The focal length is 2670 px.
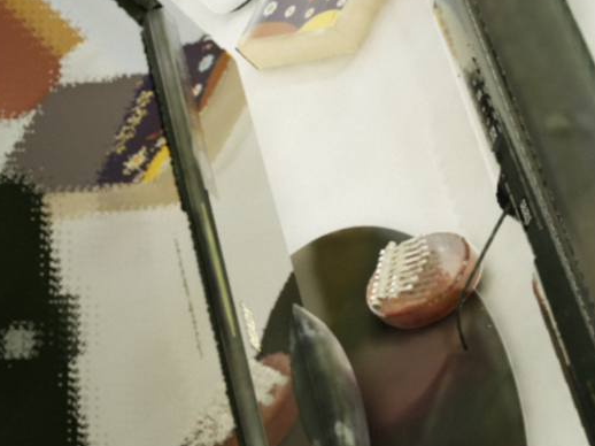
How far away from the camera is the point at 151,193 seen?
1452mm

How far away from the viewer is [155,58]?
1636 millimetres

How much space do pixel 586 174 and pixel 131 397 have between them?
280 mm

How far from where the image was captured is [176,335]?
4.379 feet

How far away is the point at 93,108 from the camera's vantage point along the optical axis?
1468 mm

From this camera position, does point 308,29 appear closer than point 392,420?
No

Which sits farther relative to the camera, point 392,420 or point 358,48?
point 358,48

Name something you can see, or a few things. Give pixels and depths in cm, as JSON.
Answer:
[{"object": "small kalimba", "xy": [394, 293], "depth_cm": 149.1}]

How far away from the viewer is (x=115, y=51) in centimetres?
157.5

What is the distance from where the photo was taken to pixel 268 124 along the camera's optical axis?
1765mm

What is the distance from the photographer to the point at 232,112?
1.662m

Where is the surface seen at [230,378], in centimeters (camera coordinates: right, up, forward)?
(-3.4, -7.9, 135.8)

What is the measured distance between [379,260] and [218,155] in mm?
125

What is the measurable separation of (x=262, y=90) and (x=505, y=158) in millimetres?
423

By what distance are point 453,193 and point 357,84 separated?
174mm

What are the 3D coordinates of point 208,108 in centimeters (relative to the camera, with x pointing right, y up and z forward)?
(-5.4, 6.9, 162.2)

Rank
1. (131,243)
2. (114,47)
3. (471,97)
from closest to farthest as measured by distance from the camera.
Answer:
1. (131,243)
2. (471,97)
3. (114,47)

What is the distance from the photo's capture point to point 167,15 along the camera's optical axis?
1683mm
